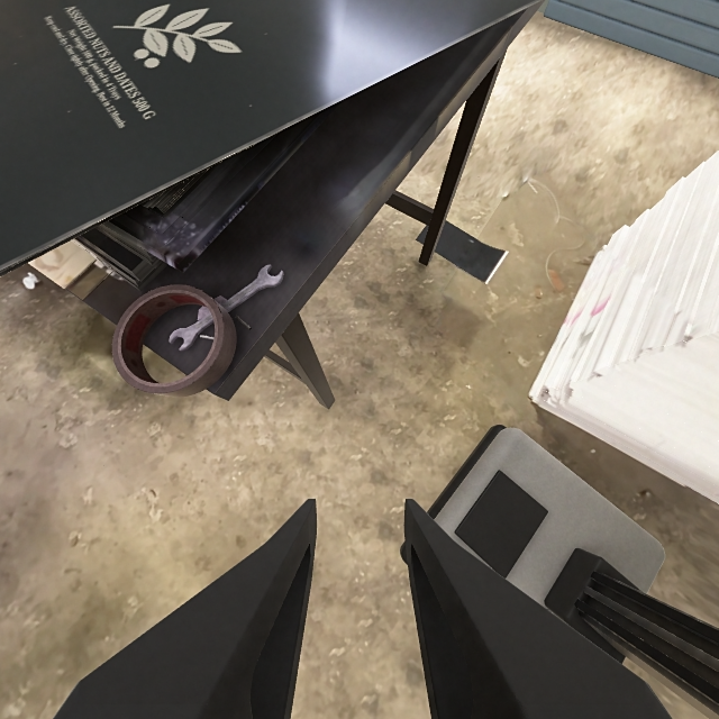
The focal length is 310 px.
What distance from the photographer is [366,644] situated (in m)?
0.846

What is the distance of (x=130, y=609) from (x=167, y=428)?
0.504 m

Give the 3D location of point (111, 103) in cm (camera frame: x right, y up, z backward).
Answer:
(-18.2, 18.8, -22.5)

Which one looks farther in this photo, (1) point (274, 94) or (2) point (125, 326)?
(2) point (125, 326)

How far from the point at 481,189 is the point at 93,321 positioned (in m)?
1.654

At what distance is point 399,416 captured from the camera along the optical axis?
1039mm

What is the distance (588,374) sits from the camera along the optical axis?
2.671 ft

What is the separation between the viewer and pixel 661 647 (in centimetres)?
48.6

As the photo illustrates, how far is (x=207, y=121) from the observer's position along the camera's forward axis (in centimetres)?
21.9

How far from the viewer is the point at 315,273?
0.307 meters

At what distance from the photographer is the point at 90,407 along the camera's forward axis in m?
1.049

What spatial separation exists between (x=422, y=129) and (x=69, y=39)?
0.331 meters

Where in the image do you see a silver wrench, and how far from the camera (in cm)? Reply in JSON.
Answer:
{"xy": [271, 281], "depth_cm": 29.4}

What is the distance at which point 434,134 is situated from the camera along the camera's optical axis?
1.266 feet

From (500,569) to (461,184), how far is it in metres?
1.416

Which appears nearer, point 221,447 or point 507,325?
point 221,447

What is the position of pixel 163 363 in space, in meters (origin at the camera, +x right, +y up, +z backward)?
(-0.702, -0.014, -1.097)

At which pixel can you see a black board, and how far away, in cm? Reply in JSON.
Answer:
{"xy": [453, 240], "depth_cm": 125.5}

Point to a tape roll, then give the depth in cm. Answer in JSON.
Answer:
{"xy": [125, 362], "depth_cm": 25.1}

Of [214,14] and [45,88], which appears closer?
[45,88]
